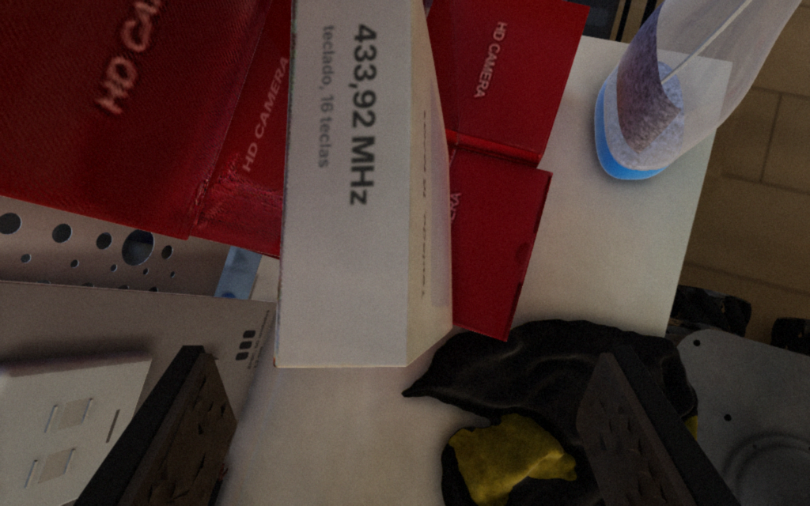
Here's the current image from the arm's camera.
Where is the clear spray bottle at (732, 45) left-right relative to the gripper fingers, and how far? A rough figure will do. 17 centimeters to the right.
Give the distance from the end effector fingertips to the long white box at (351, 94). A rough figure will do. The gap is 8 centimeters.
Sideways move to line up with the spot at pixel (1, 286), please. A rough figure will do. Something like 18 centimeters to the left.
